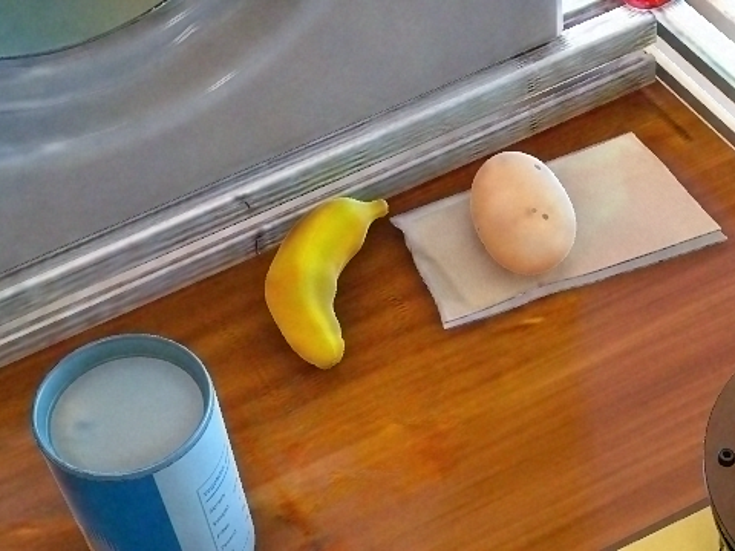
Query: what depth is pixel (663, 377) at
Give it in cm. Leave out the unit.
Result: 61.5
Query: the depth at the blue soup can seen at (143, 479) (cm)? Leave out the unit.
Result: 51.0
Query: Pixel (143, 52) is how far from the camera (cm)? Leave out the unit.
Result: 63.7
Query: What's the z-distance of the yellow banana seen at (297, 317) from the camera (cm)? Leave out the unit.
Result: 62.9
